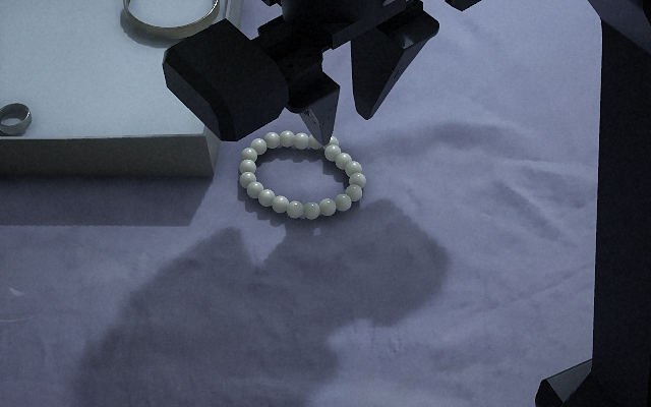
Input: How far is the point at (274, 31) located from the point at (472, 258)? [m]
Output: Approximately 0.175 metres
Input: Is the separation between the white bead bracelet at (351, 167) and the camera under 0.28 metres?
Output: No
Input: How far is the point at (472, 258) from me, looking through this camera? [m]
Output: Approximately 0.642 metres
